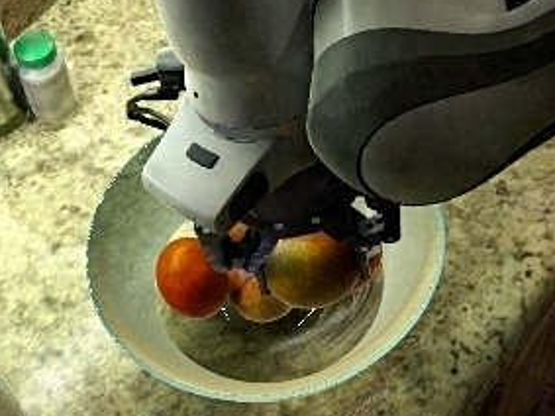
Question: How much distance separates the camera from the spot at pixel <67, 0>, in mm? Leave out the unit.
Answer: 1140

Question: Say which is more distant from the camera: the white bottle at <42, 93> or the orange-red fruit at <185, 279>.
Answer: white bottle

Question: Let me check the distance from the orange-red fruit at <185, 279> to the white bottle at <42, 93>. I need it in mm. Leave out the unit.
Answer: 302

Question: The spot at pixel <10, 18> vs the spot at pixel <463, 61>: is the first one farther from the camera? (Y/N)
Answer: Y

